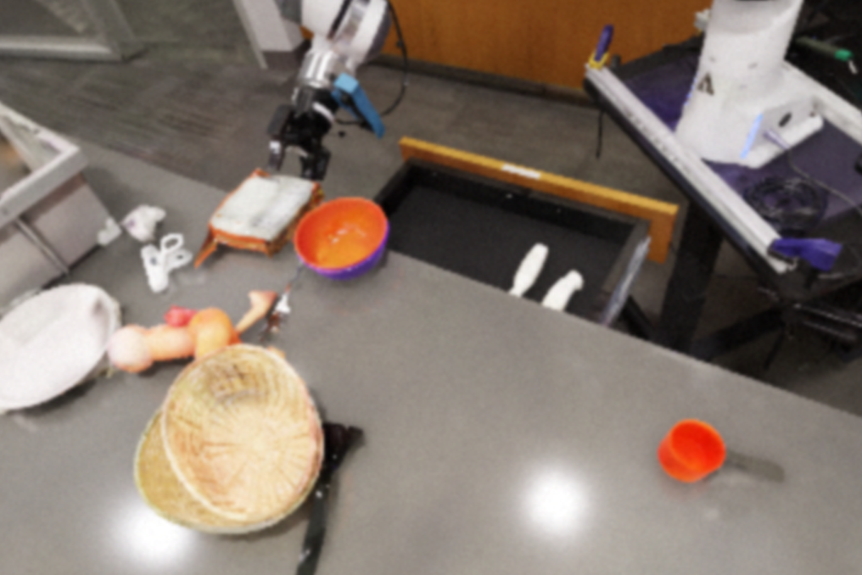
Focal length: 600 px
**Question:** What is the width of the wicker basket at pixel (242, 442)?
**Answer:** about 0.165 meters

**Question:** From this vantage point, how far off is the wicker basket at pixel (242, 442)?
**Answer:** about 0.737 meters

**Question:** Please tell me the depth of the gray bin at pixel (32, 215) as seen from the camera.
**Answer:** about 0.906 meters

